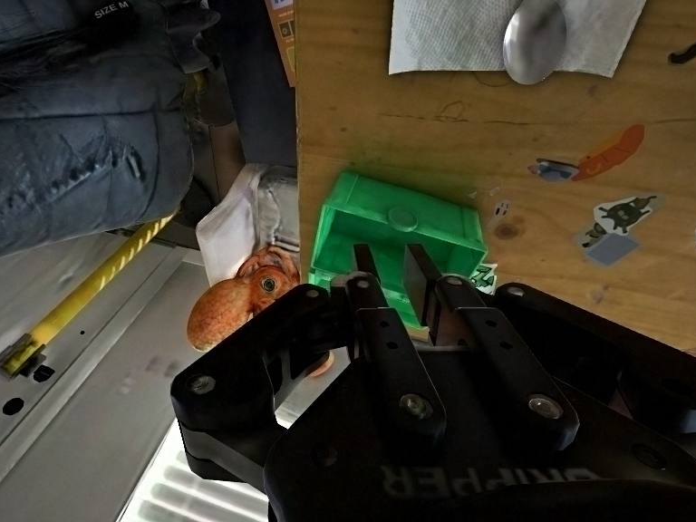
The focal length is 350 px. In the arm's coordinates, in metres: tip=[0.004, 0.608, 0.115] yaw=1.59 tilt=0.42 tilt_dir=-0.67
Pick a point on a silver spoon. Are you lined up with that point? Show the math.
Silver spoon: pixel (530, 47)
Where the gripper would land: (414, 124)
Offset right in the image ~ 0.063 m
Offset up in the image ~ 0.060 m
Image right, in the arm's axes = (cos(yaw), sin(yaw)) = (cos(1.59), sin(1.59)) = (-0.019, 1.000)
Image up, in the arm's axes = (-sin(yaw), cos(yaw)) = (-1.000, -0.019)
Move = offset right * image right + offset up * image up = 0.063 * (-0.019, 1.000) + 0.060 * (-1.000, -0.019) = (-0.061, 0.062) m
Goal = tip + move = (0.004, 0.608) + (-0.061, 0.062) = (-0.057, 0.670) m
Distance to move = sqrt((-0.061)**2 + 0.062**2) = 0.087 m
Lined up (within 0.02 m)? 0.087 >= 0.02, so no
